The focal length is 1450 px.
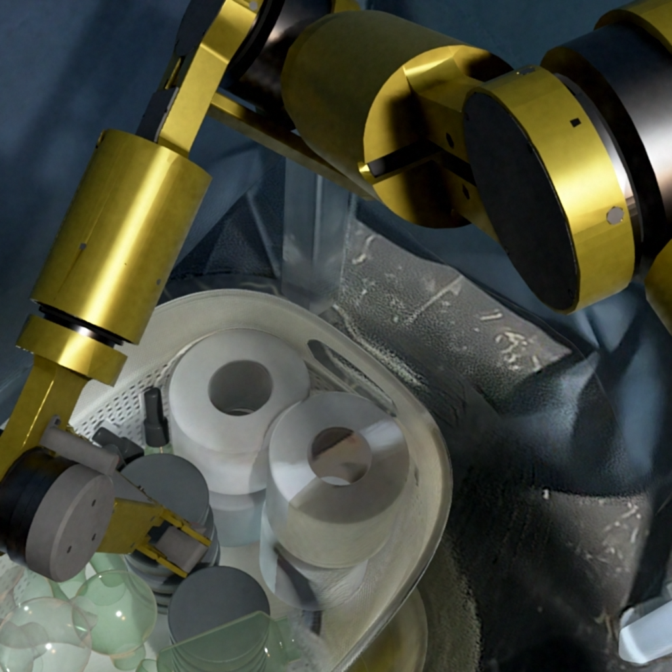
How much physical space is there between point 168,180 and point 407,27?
0.573ft

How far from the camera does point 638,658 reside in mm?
1507

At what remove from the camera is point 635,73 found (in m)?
0.51

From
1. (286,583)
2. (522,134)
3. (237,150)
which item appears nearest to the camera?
(522,134)

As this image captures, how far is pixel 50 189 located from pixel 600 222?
0.83m

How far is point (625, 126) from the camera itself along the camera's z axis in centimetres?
51.5

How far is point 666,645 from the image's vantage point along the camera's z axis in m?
1.45

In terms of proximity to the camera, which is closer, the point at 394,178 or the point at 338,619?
the point at 394,178

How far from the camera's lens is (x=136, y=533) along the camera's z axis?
1.00 meters

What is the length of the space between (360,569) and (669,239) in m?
0.73

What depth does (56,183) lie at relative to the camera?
49.46 inches

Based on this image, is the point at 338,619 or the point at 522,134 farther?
the point at 338,619

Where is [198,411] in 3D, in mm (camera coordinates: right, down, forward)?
(-109, 60, 1149)

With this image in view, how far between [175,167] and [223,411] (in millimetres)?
483

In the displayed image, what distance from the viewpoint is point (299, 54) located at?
2.395ft

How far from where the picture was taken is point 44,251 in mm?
1325

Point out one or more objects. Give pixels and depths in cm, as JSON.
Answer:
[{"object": "white paper roll", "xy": [309, 506], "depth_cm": 108.9}]

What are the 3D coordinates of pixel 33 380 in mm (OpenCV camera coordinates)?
(-163, 24, 780)
